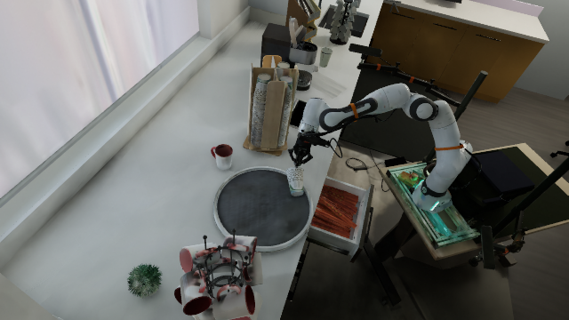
> Which of the hanging mug at (189, 295) and the patterned paper cup at (292, 179) is the camera farther from?
The patterned paper cup.
> Which of the wooden cup holder at (277, 98) and the potted plant is the camera farther from?
The wooden cup holder.
> real length of the hanging mug at (189, 295)?
0.13 meters.
